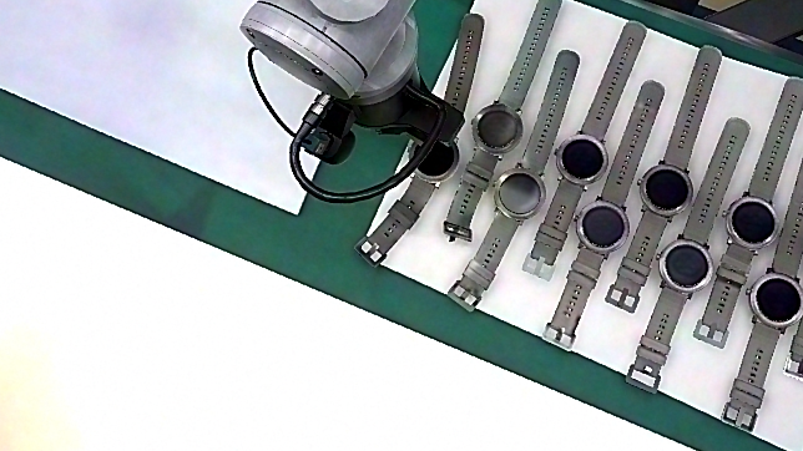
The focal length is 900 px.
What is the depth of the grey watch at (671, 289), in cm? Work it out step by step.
Actual size ~ 25.5 cm
Edges: (627, 383), (750, 127)
Apparent size = sqrt((750 - 627)**2 + (383 - 127)**2) = 284 px
Depth = focal length * actual size / apparent size = 900 * 25.5 / 284 = 80.8 cm
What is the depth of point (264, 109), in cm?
84.9
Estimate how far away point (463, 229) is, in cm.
80.6
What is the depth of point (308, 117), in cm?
59.4
